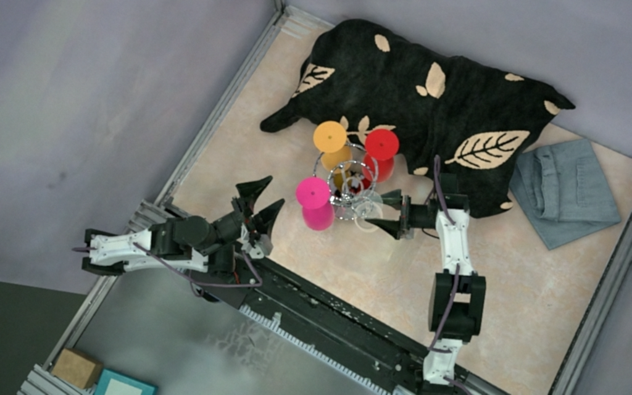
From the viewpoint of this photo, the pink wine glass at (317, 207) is 4 ft away.
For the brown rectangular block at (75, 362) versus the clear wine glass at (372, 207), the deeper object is the brown rectangular block.
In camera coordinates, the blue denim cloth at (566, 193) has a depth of 5 ft.
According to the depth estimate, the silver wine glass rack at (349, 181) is 5 ft from the camera.
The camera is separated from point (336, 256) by 5 ft.
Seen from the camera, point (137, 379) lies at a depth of 5 ft.
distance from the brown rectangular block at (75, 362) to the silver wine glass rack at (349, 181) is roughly 3 ft
